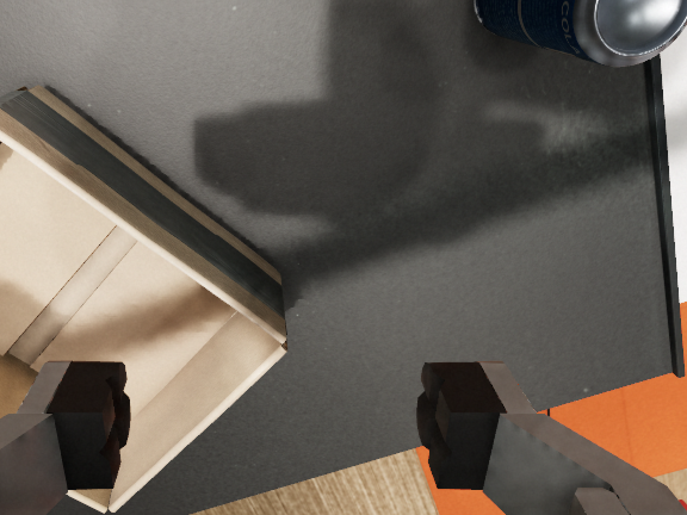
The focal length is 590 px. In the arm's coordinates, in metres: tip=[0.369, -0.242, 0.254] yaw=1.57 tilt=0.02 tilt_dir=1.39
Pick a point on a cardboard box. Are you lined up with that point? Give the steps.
Cardboard box: at (144, 277)
Where the gripper would land: (256, 96)
Error right in the image ~ -0.082 m
Error up in the image ~ -0.127 m
Image right, in the arm's axes = (cos(yaw), sin(yaw)) = (cos(1.57), sin(1.57)) = (0.001, 1.000)
Image up, in the arm's axes = (-sin(yaw), cos(yaw)) = (-1.000, 0.001)
Move = error right * image right + error up * image up = -0.082 * (0.001, 1.000) + (-0.127) * (-1.000, 0.001) = (0.127, -0.082) m
New position = tip + move = (0.369, -0.242) + (0.127, -0.082) = (0.496, -0.324) m
Length of the move = sqrt(0.127**2 + (-0.082)**2) = 0.151 m
Lined up (within 0.02 m)? 0.151 >= 0.02, so no
